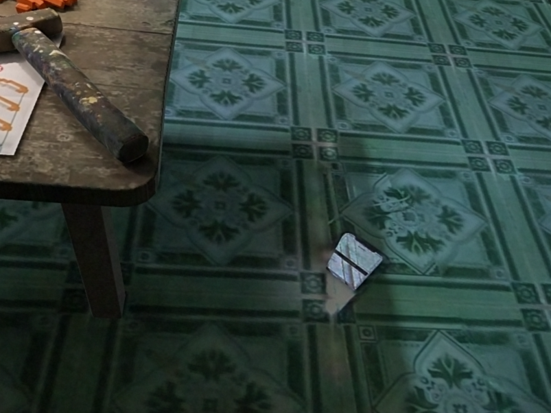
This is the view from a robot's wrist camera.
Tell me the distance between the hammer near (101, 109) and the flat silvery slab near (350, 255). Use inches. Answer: 19.2 inches
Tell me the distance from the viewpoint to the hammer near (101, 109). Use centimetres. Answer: 43.4 centimetres
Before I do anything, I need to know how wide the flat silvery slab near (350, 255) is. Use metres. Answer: 0.066 metres
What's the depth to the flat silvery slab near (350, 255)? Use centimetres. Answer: 81.0 centimetres
